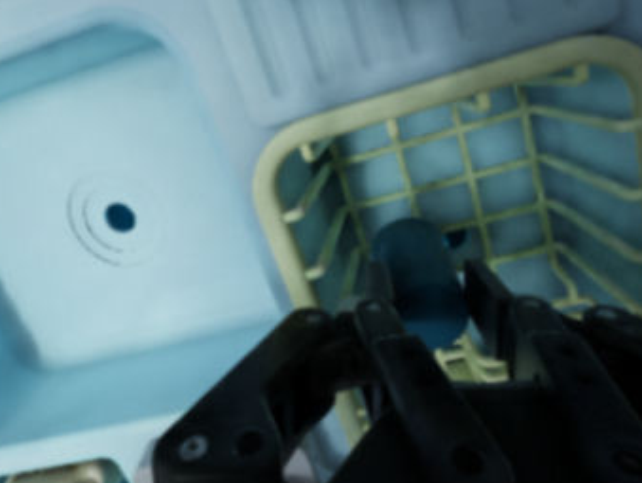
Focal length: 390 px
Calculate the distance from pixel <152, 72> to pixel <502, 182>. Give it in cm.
18.6 centimetres.
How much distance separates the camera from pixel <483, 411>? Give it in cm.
8.9 centimetres.
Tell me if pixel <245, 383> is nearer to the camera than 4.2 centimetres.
No.
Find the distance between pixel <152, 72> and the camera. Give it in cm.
18.8 centimetres.
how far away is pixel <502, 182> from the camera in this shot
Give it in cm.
19.4 centimetres.
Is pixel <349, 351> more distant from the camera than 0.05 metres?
Yes.
